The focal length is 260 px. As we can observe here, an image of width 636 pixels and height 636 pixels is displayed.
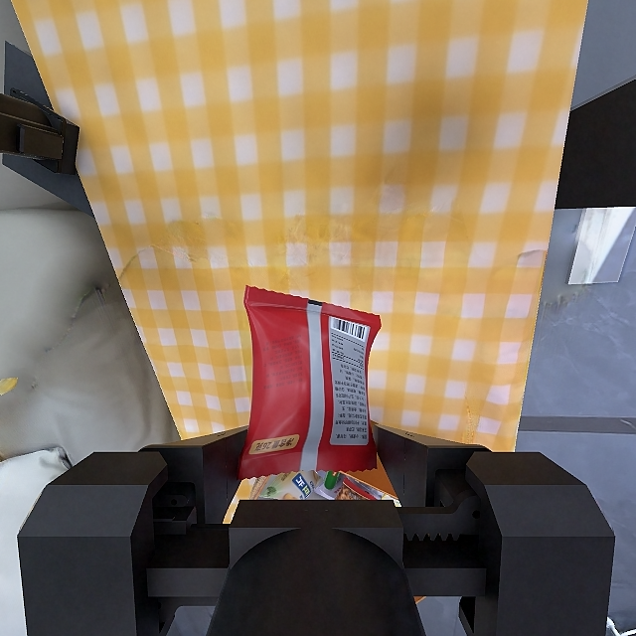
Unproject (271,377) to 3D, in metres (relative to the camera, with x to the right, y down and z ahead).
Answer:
(-0.025, 0.032, 0.143)

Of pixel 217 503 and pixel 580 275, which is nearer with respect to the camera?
pixel 217 503

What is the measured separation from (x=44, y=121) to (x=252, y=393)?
0.41 meters

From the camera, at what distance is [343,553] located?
66 millimetres

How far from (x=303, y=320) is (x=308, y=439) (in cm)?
6.7

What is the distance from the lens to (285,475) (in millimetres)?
399

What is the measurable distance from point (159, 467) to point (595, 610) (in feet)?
0.48

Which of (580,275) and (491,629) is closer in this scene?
(491,629)

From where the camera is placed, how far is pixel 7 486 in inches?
20.03

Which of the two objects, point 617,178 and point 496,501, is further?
point 617,178

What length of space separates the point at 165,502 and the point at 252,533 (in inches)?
2.07

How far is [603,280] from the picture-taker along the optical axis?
0.63 metres

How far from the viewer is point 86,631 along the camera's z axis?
7.9 centimetres

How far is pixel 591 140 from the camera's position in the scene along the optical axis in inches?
13.77

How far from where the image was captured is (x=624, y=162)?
1.055ft

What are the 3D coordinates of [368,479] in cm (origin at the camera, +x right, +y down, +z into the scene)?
(6.0, 19.4, 31.3)

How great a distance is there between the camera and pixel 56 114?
0.975ft
